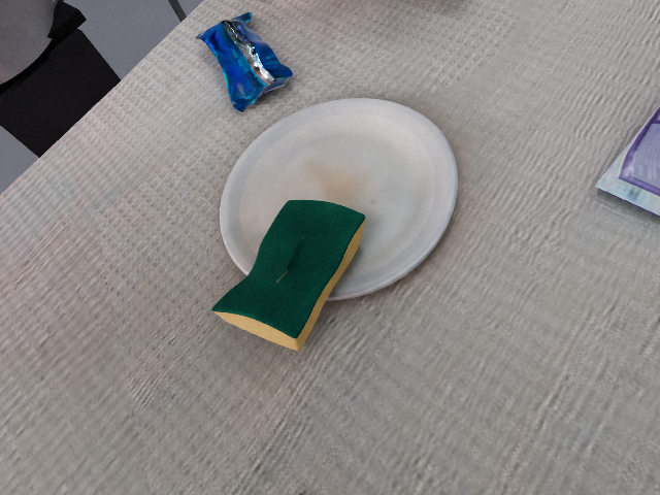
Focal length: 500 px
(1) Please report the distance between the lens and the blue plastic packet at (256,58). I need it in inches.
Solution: 17.3
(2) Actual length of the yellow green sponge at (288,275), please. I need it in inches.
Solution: 3.9
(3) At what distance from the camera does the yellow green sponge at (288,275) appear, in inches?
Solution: 12.2
